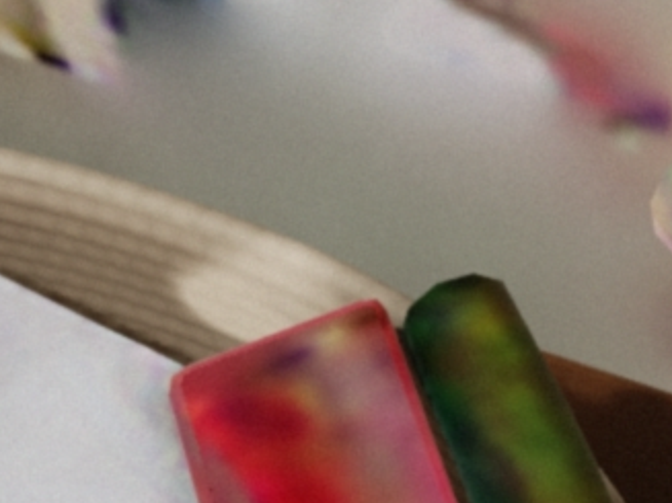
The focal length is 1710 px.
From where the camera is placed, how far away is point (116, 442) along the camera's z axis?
11.94 inches

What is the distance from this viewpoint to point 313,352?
300mm

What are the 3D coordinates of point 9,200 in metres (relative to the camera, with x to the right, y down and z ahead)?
(-0.068, -0.011, 0.365)

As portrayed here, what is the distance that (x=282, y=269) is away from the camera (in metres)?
0.343

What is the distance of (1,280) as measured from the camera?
1.078 ft

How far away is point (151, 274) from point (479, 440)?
10.9 cm

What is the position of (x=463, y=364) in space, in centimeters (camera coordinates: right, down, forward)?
(2.2, 1.9, 29.3)

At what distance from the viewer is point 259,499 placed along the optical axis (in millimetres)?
281

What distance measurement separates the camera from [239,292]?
0.355 m

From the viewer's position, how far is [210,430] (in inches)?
11.43

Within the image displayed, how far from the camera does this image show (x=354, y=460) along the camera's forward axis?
285 mm

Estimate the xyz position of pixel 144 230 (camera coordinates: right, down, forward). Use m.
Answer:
(-0.039, -0.004, 0.355)

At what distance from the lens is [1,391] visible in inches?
12.23
